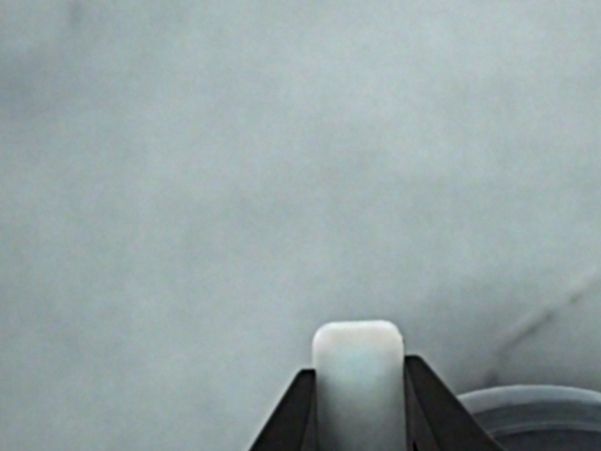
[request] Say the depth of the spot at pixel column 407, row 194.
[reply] approx. 17.3 centimetres
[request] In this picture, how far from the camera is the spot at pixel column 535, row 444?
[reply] approx. 17.6 centimetres
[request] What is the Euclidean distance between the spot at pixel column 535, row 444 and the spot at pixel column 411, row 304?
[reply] approx. 5.5 centimetres
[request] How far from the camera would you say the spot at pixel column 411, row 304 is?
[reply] approx. 17.7 centimetres
